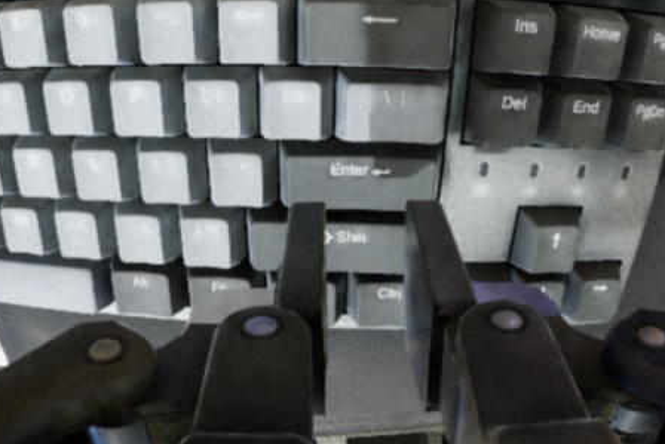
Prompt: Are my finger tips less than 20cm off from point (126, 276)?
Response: yes

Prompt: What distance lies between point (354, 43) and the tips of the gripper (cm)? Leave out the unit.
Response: 4.5

